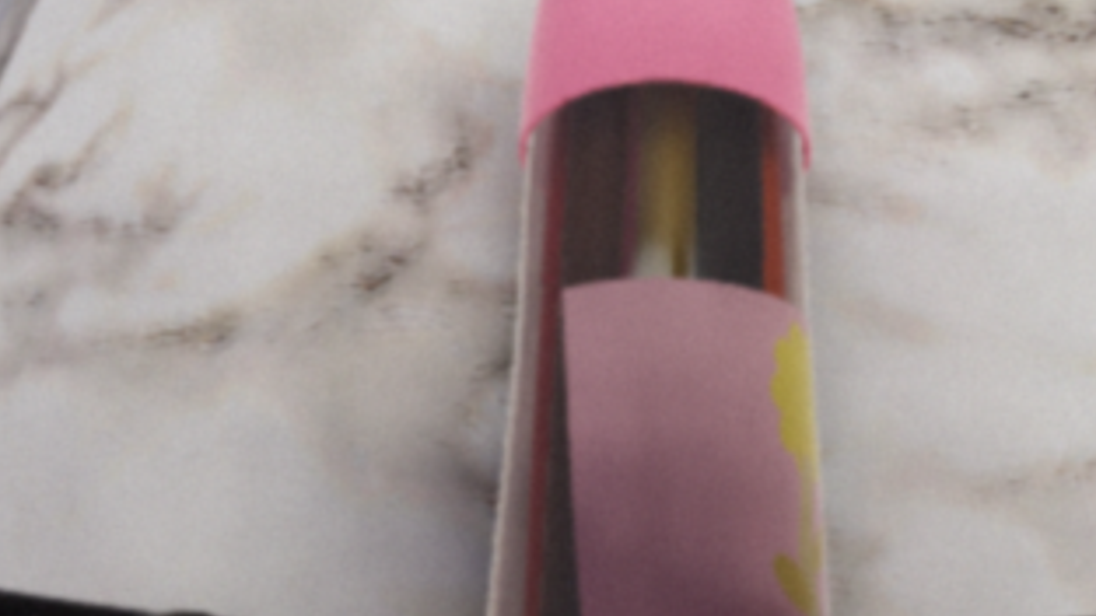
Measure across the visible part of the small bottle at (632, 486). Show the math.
Physical size ≈ 3.7 cm
Edge pixels: (501, 486), (818, 486)
Size in the image = 818 − 501 = 317 px
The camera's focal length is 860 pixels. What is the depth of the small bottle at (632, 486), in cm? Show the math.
Distance from the camera = focal length × physical size ÷ size in the image = 860 × 3.7 ÷ 317 = 10.0 cm
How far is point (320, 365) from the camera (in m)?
0.138
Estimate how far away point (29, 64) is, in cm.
16.0
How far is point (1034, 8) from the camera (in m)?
0.159
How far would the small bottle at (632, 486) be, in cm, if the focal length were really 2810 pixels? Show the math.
Distance from the camera = focal length × physical size ÷ size in the image = 2810 × 3.7 ÷ 317 = 32.8 cm
